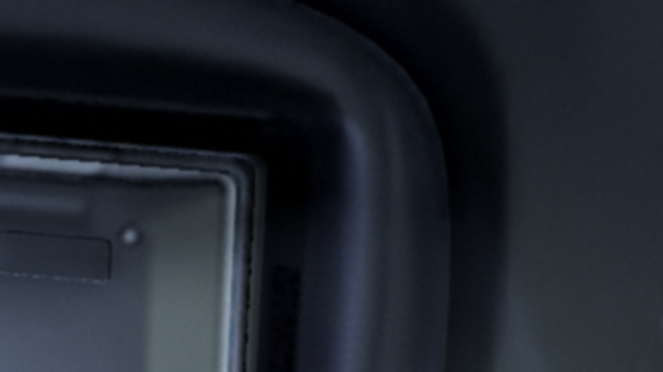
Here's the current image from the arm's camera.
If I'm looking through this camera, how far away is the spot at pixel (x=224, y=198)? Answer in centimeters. 16.1cm, roughly.
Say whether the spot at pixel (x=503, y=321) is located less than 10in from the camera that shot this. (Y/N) Y.
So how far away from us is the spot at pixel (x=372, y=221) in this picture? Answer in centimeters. Close to 17.6cm.
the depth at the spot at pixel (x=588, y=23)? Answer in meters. Roughly 0.172m from the viewpoint.
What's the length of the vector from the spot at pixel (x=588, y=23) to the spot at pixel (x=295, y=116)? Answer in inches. approx 2.8in
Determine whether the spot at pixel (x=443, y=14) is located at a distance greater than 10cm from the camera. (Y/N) Y.
